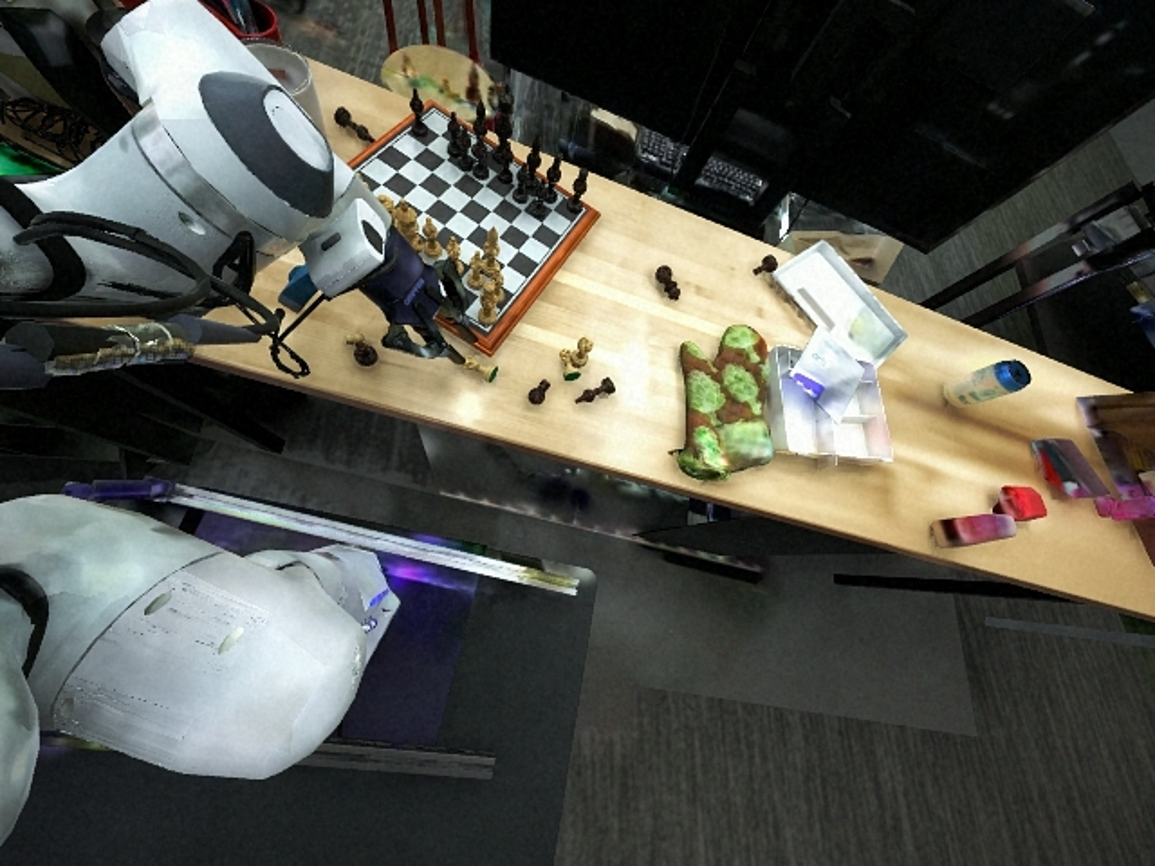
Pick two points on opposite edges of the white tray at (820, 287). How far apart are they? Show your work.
Actual span: about 29.0 cm
Edge pixels: (796, 256), (887, 357)
Span in pixels = sqrt((887 - 796)^2 + (357 - 256)^2) = 136 px
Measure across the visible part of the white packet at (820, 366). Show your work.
Actual span: about 12.4 cm
Edge pixels: (804, 350), (851, 397)
Span in pixels = sqrt((851 - 804)^2 + (397 - 350)^2) = 66 px
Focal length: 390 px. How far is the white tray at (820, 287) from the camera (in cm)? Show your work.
Depth = focal length * actual span / span in pixels = 390 * 29.0 / 136 = 83.2 cm
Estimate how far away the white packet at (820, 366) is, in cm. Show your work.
Depth = focal length * actual span / span in pixels = 390 * 12.4 / 66 = 73.3 cm
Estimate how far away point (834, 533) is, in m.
0.708
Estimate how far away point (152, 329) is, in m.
0.113
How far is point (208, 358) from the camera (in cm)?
52.0
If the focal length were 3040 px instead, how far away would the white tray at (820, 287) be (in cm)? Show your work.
Depth = focal length * actual span / span in pixels = 3040 * 29.0 / 136 = 648.2 cm
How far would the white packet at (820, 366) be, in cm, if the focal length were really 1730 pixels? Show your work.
Depth = focal length * actual span / span in pixels = 1730 * 12.4 / 66 = 325.0 cm
